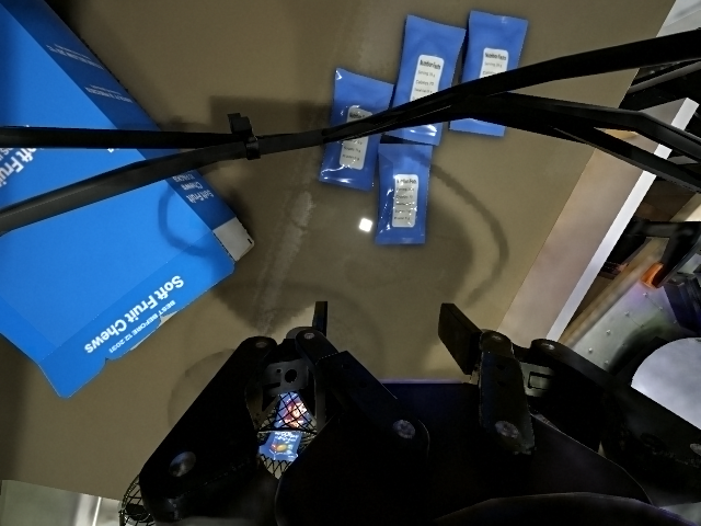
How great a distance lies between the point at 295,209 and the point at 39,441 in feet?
1.263

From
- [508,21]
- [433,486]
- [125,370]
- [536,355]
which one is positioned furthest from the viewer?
[125,370]

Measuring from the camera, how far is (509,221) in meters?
0.271

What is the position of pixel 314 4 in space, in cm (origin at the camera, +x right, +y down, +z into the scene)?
(-2.9, -20.8, 21.7)

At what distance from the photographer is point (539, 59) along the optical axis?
23.7cm

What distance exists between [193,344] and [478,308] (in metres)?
0.306

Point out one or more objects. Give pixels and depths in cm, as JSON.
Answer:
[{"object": "snack packets", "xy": [393, 184], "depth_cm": 24.2}, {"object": "black basket", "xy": [273, 429], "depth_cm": 19.0}]

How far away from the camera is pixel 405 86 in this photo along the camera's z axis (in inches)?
8.95

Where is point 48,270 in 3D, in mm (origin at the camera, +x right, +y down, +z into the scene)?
(-225, 5, 200)

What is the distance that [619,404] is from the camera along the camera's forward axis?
8.0cm

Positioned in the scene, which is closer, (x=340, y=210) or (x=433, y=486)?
(x=433, y=486)

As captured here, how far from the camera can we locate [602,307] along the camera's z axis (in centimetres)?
42.7

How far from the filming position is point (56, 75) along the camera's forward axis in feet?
0.559

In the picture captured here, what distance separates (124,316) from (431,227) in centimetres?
27.2

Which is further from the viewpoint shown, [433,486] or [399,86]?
[399,86]

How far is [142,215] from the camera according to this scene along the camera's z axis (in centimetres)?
19.8

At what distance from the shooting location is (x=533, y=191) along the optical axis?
0.265 metres

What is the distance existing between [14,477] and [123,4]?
1.643 ft
